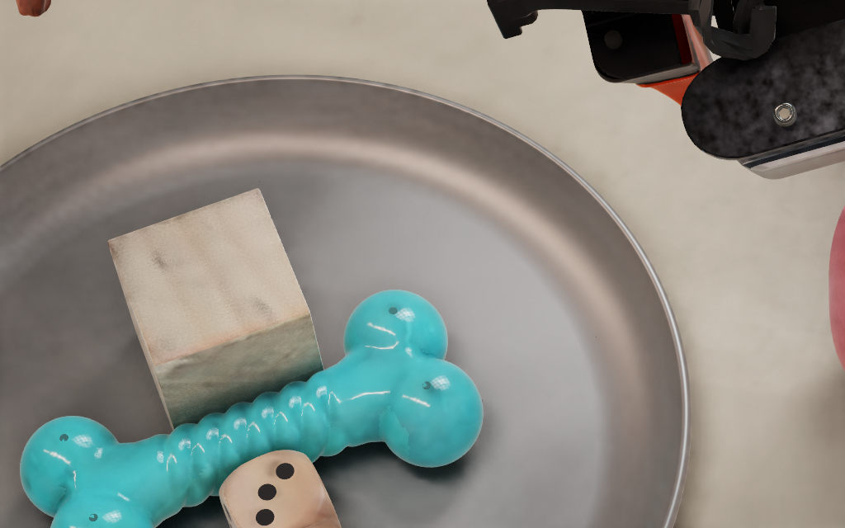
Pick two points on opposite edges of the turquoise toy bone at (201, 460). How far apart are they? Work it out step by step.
Actual span ≈ 12.3 cm
Endpoints: (53, 518), (451, 363)
Span in the image = √((451 − 53)² + (518 − 363)²) = 427 px
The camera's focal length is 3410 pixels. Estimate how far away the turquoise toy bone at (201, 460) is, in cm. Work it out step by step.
Depth = focal length × actual span / span in the image = 3410 × 12.3 / 427 = 98.2 cm
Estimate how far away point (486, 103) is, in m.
1.083
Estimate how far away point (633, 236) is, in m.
1.026
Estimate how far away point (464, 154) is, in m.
1.063
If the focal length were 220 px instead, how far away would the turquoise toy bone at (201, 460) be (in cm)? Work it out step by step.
Depth = focal length × actual span / span in the image = 220 × 12.3 / 427 = 6.3 cm
